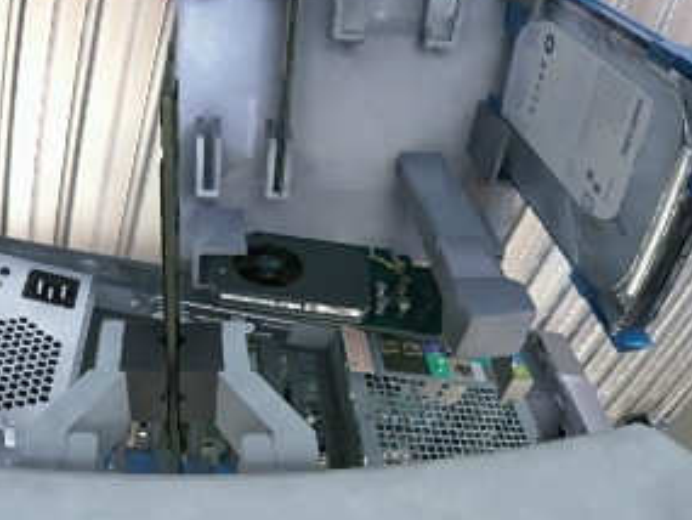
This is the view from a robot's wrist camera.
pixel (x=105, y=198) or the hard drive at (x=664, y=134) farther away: Pixel (x=105, y=198)
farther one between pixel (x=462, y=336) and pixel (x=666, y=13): Pixel (x=666, y=13)
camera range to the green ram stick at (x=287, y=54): 27.1 centimeters
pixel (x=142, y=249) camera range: 35.8 centimeters
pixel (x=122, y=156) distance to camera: 31.6 centimeters
